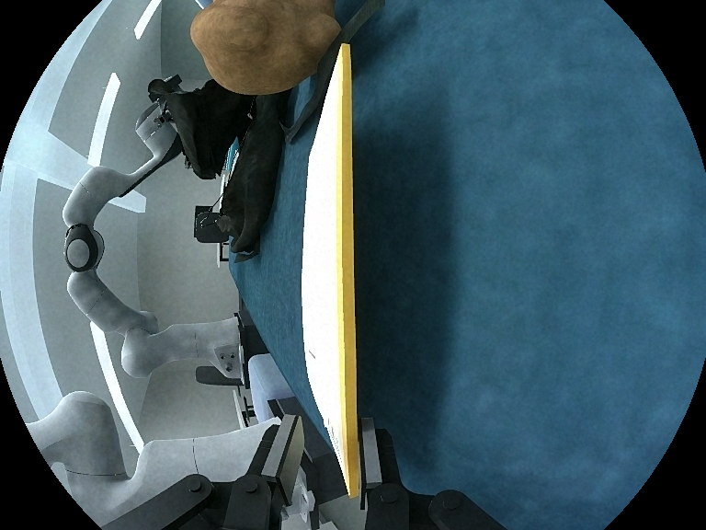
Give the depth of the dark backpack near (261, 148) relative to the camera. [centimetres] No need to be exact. Roughly 29 centimetres from the viewpoint.
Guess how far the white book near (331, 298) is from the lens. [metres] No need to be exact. I'd estimate 0.10 metres.
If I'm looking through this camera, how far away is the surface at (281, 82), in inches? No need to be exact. About 7 inches.
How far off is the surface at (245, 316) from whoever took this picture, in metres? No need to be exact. Its depth is about 0.74 metres.
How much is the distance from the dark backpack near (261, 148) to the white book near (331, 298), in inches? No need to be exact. approx 11 inches
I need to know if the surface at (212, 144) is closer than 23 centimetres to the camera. No
